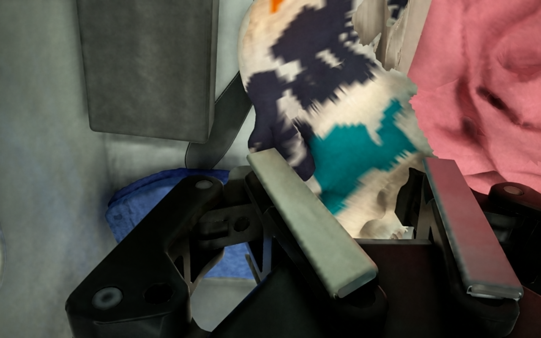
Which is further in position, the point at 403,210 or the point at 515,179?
the point at 515,179

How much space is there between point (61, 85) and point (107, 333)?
0.368ft

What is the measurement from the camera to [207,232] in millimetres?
121

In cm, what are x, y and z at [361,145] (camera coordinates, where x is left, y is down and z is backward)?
(-3.2, -0.8, -13.9)

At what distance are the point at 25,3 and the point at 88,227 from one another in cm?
10.3

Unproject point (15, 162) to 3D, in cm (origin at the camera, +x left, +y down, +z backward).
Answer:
(8.2, -0.2, -12.6)

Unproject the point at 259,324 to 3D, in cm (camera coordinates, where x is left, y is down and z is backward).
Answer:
(0.2, 3.0, -7.5)

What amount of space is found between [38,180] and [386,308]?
0.127 meters

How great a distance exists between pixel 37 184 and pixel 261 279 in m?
0.089

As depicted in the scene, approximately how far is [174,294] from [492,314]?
60 mm

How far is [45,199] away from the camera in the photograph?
0.146 metres

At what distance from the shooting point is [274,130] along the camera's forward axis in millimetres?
145

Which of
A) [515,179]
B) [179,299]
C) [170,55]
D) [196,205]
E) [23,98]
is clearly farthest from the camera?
[515,179]

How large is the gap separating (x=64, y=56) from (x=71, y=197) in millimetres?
58

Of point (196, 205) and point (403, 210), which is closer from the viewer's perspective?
point (196, 205)

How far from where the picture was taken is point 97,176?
0.193 meters

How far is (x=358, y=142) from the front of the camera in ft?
0.452

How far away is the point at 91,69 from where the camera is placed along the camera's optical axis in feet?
0.515

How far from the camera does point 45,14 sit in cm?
13.7

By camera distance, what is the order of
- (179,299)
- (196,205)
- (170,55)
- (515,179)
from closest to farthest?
(179,299) → (196,205) → (170,55) → (515,179)

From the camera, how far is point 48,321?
0.156 meters

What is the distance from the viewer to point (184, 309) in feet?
0.255

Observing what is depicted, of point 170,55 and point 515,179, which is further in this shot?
point 515,179
